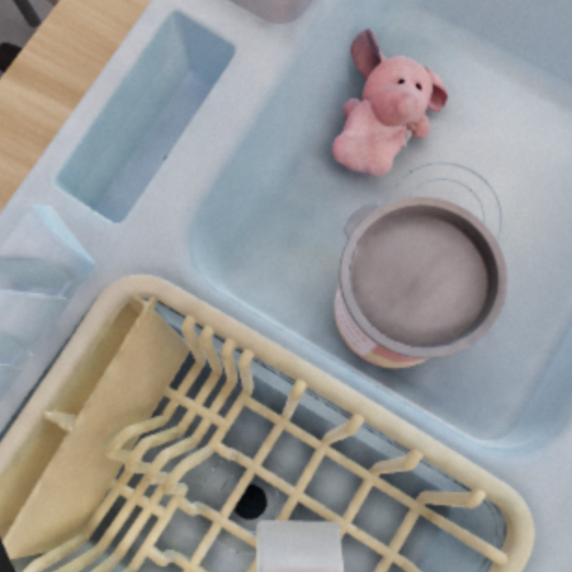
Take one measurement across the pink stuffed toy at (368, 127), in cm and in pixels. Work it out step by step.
Actual span: about 6.0 cm
Edge pixels: (346, 167), (407, 57)
Span in pixels = sqrt((407 - 346)^2 + (167 - 57)^2) = 126 px
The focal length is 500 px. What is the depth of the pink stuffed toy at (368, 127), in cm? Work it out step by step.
Distance = focal length * actual span / span in pixels = 500 * 6.0 / 126 = 23.8 cm
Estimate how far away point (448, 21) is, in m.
0.269
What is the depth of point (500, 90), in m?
0.270
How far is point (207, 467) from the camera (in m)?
0.243
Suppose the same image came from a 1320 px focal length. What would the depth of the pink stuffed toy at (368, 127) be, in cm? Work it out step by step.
Distance = focal length * actual span / span in pixels = 1320 * 6.0 / 126 = 62.9 cm
